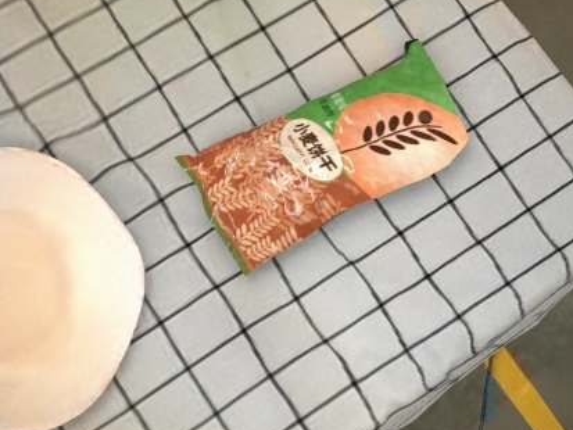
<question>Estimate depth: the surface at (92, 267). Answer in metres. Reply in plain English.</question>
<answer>It's roughly 0.604 m from the lens.</answer>
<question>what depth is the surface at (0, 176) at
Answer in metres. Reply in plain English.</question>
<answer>0.598 m or so.</answer>
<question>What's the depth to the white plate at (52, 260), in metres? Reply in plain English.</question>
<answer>Roughly 0.604 m from the viewpoint.</answer>
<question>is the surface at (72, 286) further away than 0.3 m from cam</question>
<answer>Yes</answer>
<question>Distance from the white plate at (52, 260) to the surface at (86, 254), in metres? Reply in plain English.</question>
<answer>Estimated: 0.024 m.</answer>
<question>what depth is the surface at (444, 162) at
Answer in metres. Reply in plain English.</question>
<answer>Its depth is about 0.612 m.</answer>
